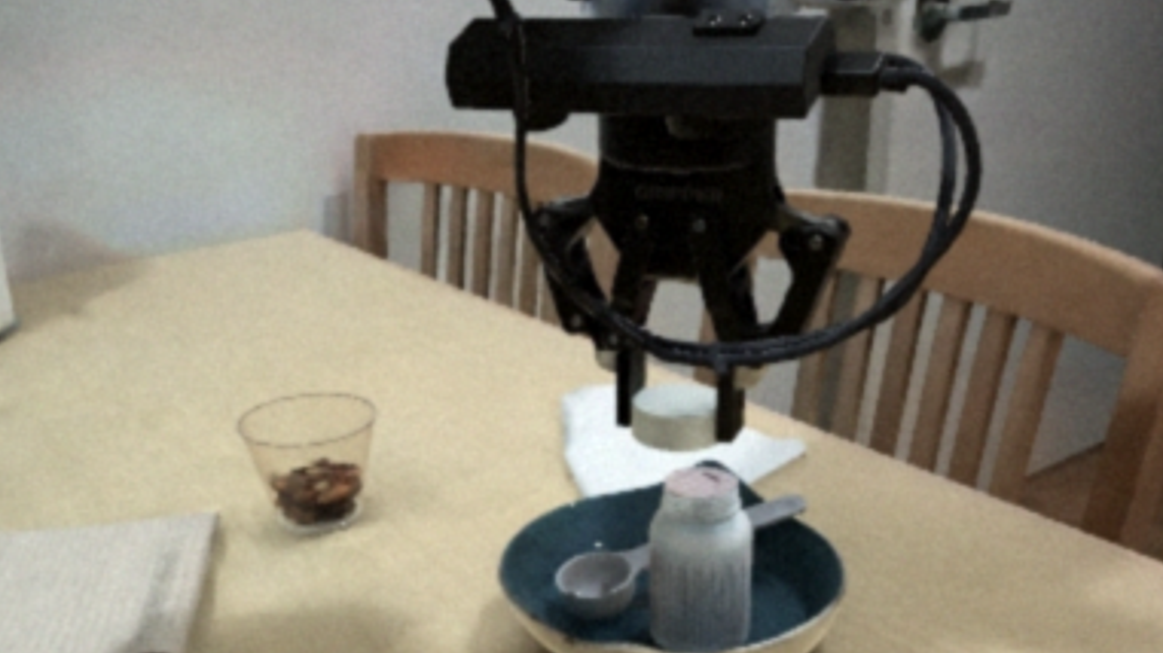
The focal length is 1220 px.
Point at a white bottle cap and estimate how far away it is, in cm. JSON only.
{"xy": [657, 410], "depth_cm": 55.0}
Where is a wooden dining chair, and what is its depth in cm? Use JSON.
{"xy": [1158, 334], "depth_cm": 82.2}
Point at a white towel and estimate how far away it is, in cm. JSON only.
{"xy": [56, 593], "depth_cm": 69.7}
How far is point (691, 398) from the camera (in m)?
0.562
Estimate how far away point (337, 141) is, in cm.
164.3
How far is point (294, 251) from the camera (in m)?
1.447
